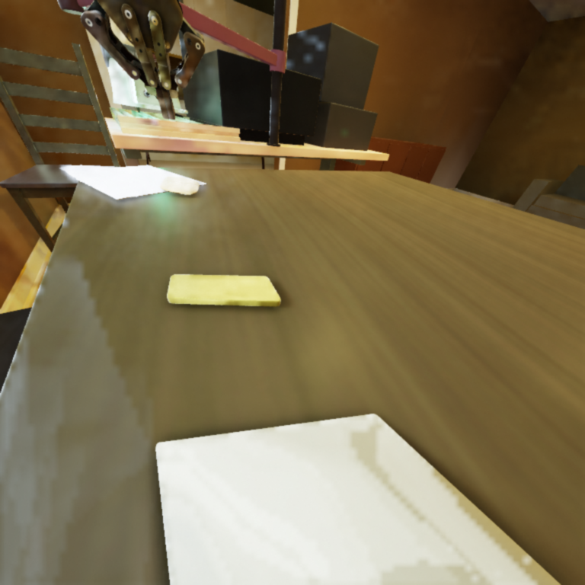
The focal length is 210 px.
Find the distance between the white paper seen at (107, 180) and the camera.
I'd estimate 363 mm.

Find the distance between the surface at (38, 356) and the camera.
I'd estimate 123 mm.

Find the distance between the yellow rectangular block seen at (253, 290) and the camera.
I'd estimate 180 mm.

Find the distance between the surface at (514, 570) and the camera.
I'd estimate 68 mm.

